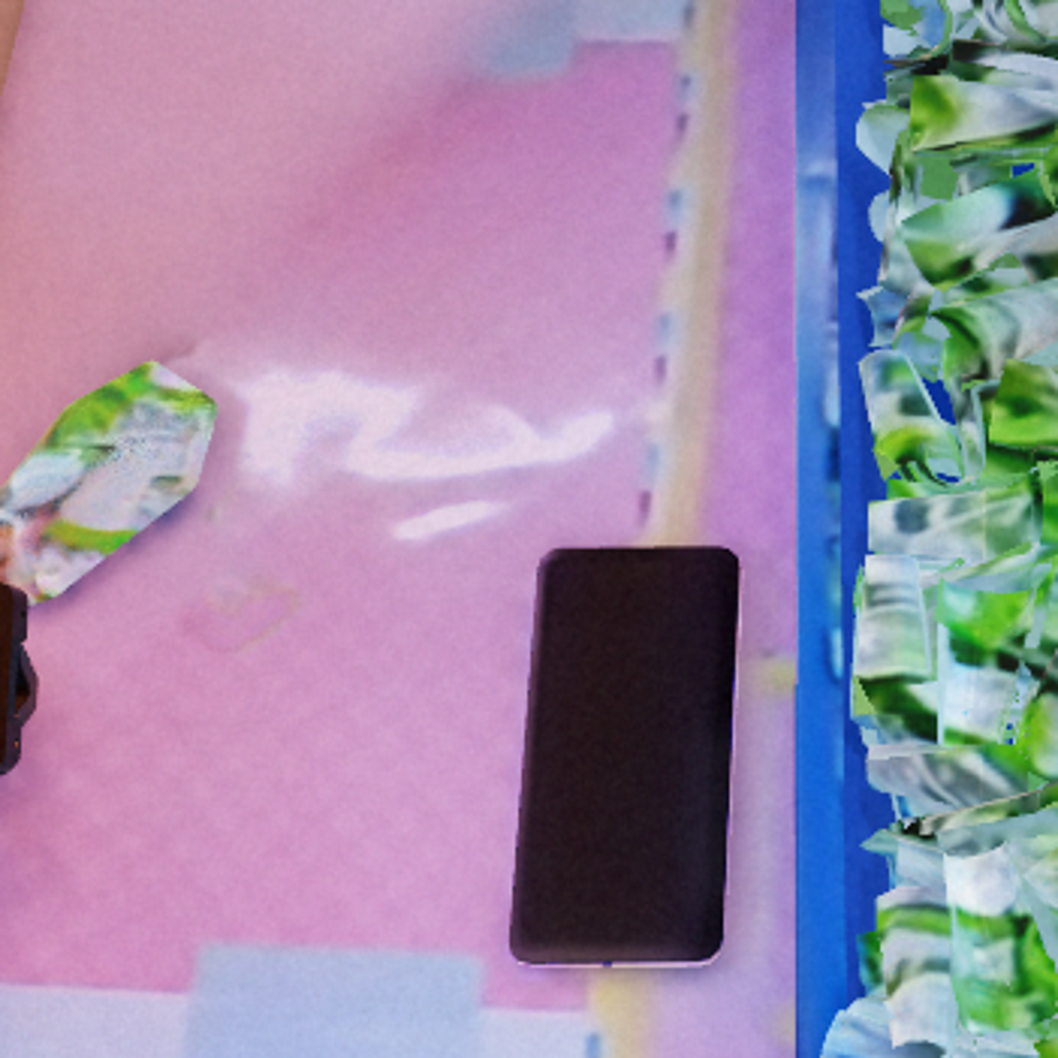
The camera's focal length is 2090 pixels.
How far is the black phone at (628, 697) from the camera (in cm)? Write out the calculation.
Physical size ≈ 16.6 cm
Opposite edges: (615, 964), (636, 545)
Size in pixels = √((636 - 615)² + (964 - 545)²) = 420 px
Depth = focal length × physical size / size in pixels = 2090 × 16.6 / 420 = 82.6 cm
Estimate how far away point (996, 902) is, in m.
0.682
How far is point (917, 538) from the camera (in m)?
0.745
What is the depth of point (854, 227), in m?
0.818
